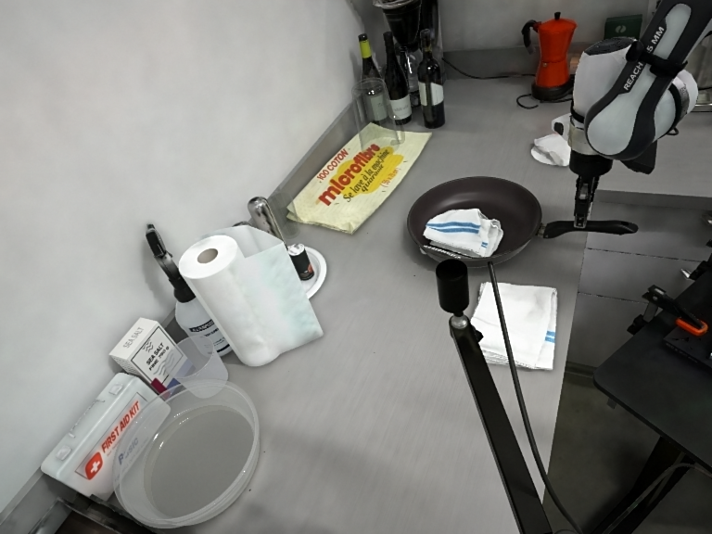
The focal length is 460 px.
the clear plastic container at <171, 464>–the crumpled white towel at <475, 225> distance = 79 centimetres
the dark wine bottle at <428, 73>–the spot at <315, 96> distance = 35 centimetres
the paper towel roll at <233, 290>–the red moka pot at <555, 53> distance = 122 centimetres
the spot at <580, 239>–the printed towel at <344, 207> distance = 62 centimetres
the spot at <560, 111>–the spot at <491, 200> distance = 49 centimetres
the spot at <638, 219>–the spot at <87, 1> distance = 130 centimetres
